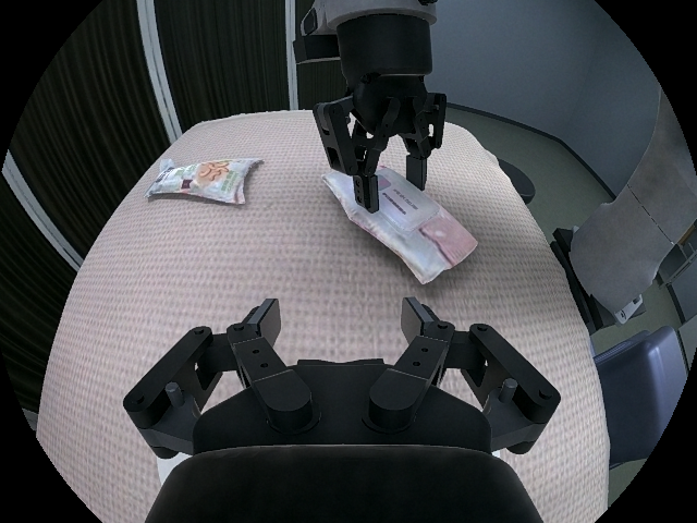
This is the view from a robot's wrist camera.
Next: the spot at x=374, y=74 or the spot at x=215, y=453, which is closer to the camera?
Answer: The spot at x=215, y=453.
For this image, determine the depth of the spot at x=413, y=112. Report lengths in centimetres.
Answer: 17.8 centimetres.
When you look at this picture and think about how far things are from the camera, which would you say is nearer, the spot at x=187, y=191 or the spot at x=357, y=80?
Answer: The spot at x=357, y=80.
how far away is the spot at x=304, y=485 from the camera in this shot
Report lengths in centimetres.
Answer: 1.8 centimetres.
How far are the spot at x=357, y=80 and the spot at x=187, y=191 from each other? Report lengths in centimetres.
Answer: 27.6 centimetres.
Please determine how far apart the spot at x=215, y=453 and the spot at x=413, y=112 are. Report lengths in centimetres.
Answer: 22.9 centimetres.
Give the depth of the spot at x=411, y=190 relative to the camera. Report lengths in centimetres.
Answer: 24.2 centimetres.
